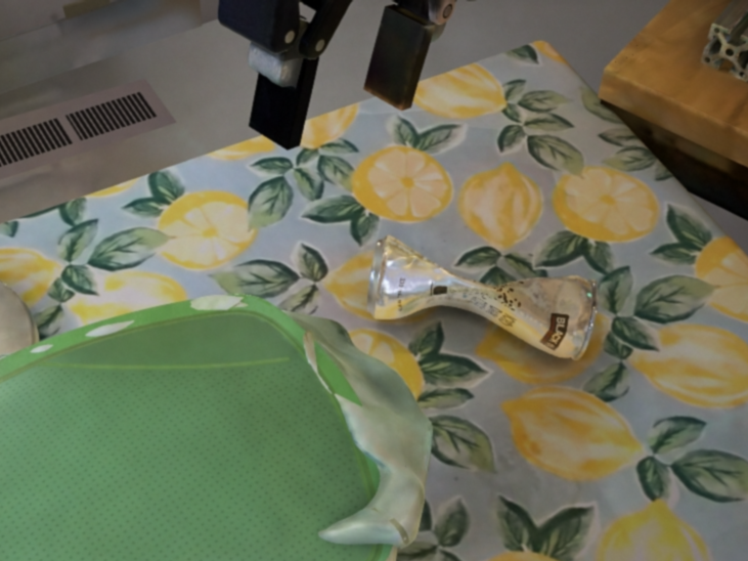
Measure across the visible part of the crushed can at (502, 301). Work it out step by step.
Physical span ≈ 14.5 cm
Opposite edges: (370, 274), (594, 321)
Span in pixels = √((594 - 370)² + (321 - 274)²) = 229 px
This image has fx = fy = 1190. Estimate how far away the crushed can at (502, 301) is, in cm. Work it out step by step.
Distance = focal length · physical span / span in pixels = 1190 · 14.5 / 229 = 75.3 cm
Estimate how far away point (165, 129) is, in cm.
203.9
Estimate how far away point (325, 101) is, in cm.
206.9
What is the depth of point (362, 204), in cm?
89.1
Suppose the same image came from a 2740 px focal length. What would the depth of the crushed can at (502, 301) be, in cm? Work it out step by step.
Distance = focal length · physical span / span in pixels = 2740 · 14.5 / 229 = 173.5 cm
